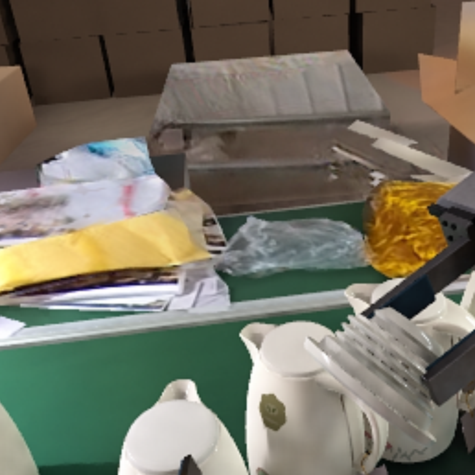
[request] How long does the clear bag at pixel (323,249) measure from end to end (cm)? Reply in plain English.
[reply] 27.0 centimetres, roughly.
